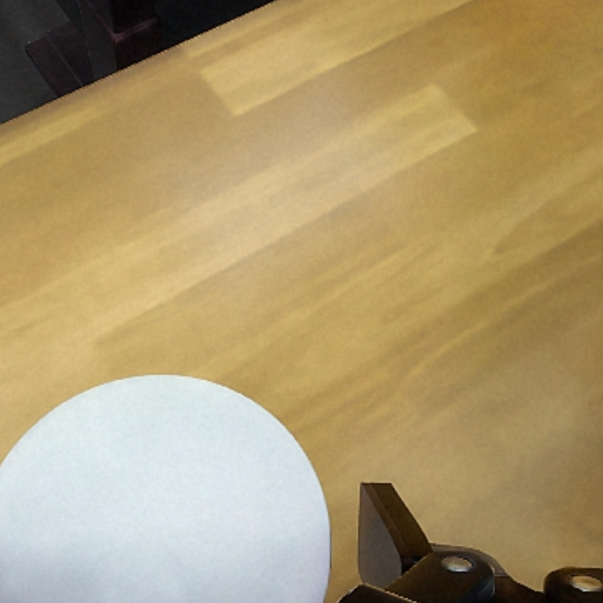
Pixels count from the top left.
Q: How much extra distance from the camera does pixel (x=289, y=425) have compared with pixel (x=242, y=563) in inches? Number only.
A: 3.8
Q: I need to know: is pixel (x=305, y=432) over 4 inches from the camera?
A: Yes
Q: Report the depth value at pixel (x=250, y=555). In inches, please. Number only.
A: 5.8
Q: Tell me the distance between the camera and pixel (x=209, y=443). In inches, please. Number only.
A: 6.1
